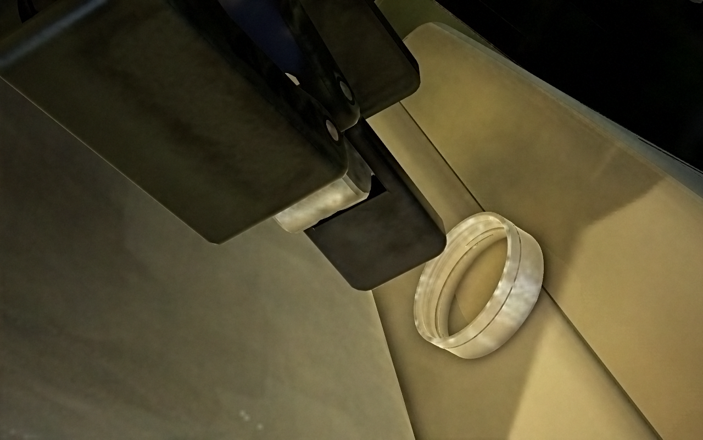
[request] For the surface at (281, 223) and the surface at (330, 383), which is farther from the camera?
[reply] The surface at (330, 383)
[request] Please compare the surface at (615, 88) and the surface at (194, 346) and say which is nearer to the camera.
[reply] The surface at (194, 346)
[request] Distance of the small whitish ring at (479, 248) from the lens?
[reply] 329 mm
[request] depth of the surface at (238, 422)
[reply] 267 mm
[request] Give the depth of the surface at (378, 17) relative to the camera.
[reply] 301 mm
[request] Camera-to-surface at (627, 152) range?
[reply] 313 mm
